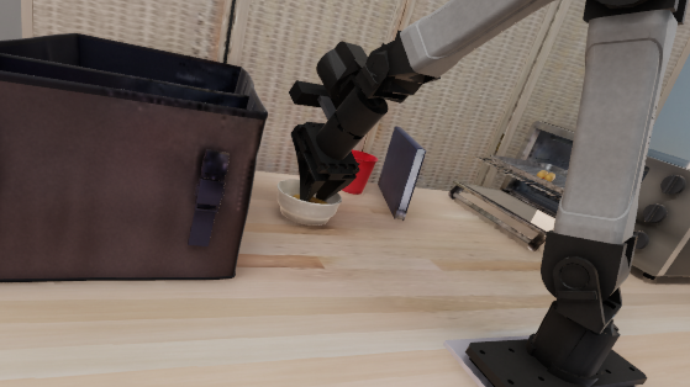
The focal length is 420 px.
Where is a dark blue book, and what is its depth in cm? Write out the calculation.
Location: (401, 148)
Opposite edges: (389, 209), (410, 136)
Span in the image = √((410 − 389)² + (209 − 136)²) = 76 px
True span ≈ 14.9 cm
Depth = focal length × true span ÷ span in the image = 420 × 14.9 ÷ 76 = 82.3 cm
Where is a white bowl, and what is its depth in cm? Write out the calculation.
Location: (307, 211)
Opposite edges: (277, 194), (334, 213)
Span in the image = √((334 − 277)² + (213 − 194)²) = 60 px
True span ≈ 9.8 cm
Depth = focal length × true span ÷ span in the image = 420 × 9.8 ÷ 60 = 68.6 cm
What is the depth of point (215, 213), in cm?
44.5
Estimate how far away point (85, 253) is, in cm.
42.1
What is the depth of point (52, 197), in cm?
38.4
